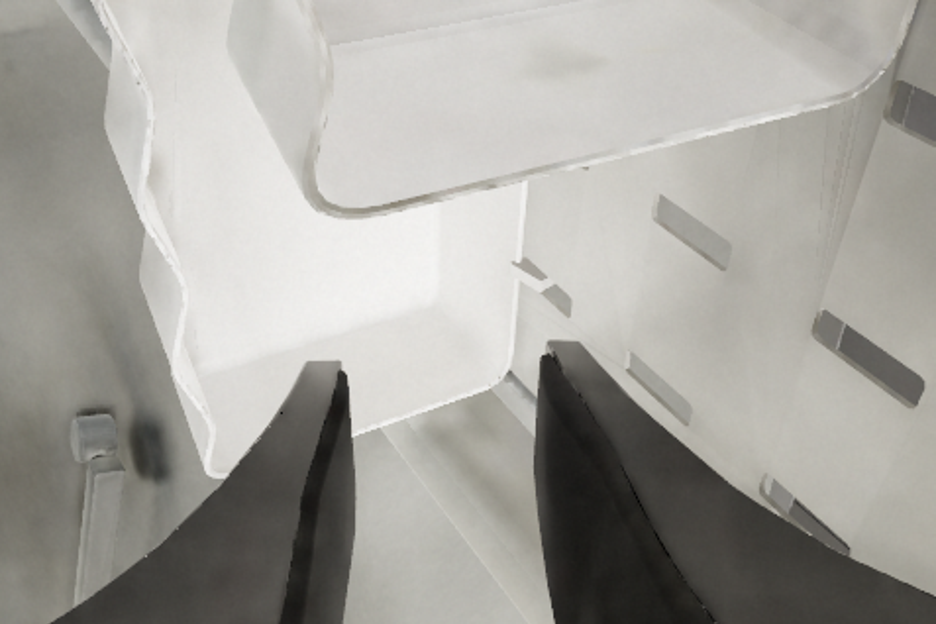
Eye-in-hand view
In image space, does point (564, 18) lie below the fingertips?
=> no
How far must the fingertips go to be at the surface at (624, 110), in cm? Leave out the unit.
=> 4.5
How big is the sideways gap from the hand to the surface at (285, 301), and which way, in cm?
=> 3.8 to the left
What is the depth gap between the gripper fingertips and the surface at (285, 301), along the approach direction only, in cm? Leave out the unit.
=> 12.9
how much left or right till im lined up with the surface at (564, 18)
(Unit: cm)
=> 1.9 to the right
